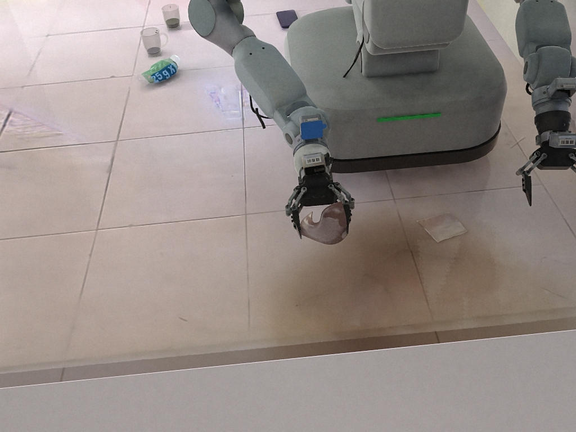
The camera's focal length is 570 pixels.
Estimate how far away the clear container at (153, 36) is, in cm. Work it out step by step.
Actual size ~ 10.3 cm
Opposite edges: (152, 27), (158, 54)
Size in the image = sqrt((158 - 152)**2 + (54 - 27)**2) = 28 px
Depth = focal length * actual size / size in the image = 570 * 10.3 / 28 = 209.7 cm
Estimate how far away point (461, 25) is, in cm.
124.7
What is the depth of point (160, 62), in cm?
209.7
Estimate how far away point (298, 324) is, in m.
1.275
